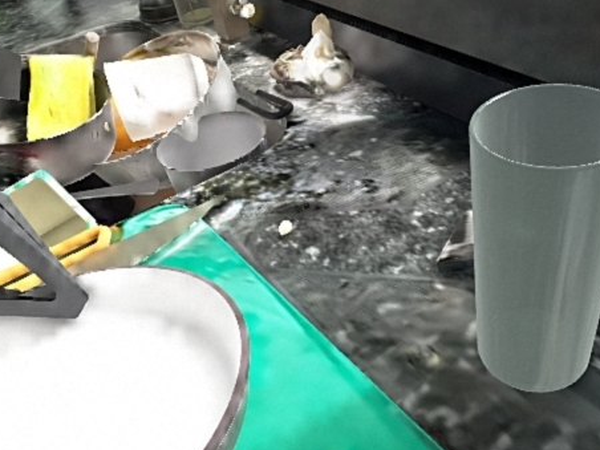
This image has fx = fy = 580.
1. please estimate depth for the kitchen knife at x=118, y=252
Approx. 45.1 cm
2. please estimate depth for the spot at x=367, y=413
Approx. 30.5 cm
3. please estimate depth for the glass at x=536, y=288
Approx. 24.9 cm
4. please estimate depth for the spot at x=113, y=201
Approx. 71.7 cm
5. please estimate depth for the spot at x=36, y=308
Approx. 32.2 cm
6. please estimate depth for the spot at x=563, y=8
Approx. 40.6 cm
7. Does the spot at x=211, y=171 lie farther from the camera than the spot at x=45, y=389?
Yes
